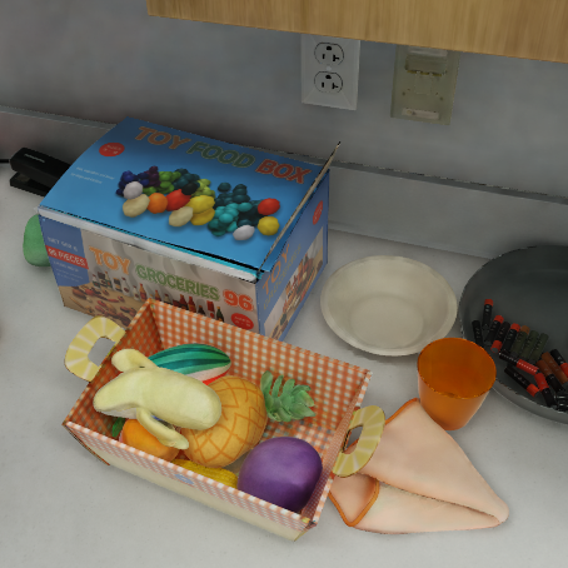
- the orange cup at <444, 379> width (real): 77 millimetres
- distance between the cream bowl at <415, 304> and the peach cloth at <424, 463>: 234 millimetres
